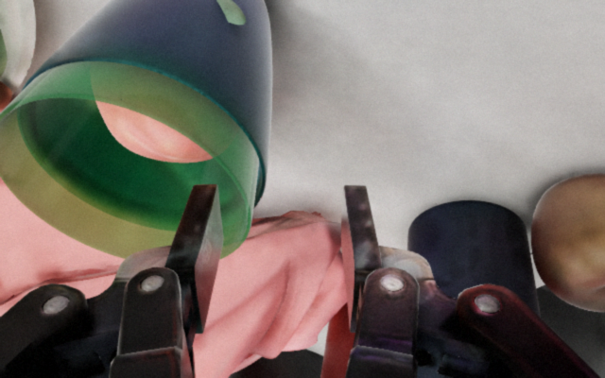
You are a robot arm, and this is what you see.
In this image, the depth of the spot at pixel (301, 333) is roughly 0.331 meters.
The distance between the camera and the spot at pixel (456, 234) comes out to 0.271 meters.
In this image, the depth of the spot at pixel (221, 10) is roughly 0.164 meters.
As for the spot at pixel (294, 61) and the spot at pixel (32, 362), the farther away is the spot at pixel (294, 61).
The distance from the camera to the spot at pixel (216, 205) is 0.143 meters.
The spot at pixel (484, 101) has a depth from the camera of 0.229 meters.
